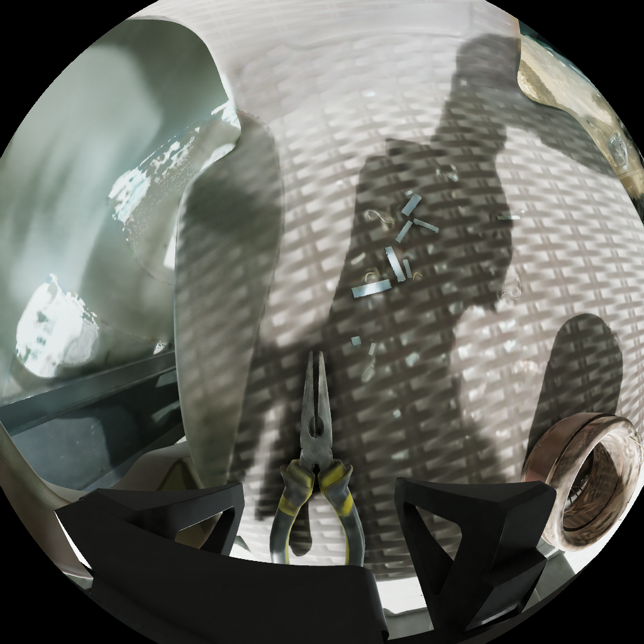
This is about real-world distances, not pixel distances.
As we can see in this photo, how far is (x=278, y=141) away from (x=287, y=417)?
8.94 inches

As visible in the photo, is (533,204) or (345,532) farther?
(533,204)

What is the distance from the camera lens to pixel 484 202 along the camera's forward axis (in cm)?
16.6

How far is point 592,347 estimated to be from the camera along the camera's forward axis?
0.123 meters

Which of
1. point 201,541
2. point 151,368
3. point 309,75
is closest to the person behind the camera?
point 201,541

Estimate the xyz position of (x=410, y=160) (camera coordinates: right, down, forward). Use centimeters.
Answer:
(7.7, -14.1, 17.6)

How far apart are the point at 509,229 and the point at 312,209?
0.555ft

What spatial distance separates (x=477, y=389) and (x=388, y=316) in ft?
0.290

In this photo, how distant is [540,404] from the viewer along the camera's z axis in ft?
0.447

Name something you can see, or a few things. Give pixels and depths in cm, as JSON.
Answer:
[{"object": "hollow brown ring", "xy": [561, 440], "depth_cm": 9.5}]

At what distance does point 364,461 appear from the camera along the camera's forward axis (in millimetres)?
152

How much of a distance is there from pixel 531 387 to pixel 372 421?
0.133m

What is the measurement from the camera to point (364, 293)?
172mm

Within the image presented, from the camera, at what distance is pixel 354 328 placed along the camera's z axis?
0.563 ft

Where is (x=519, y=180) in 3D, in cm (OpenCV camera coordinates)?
(18.3, -13.2, 15.3)

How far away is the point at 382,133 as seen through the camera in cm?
17.4

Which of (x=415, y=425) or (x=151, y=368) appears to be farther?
(x=151, y=368)

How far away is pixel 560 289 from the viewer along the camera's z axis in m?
0.142
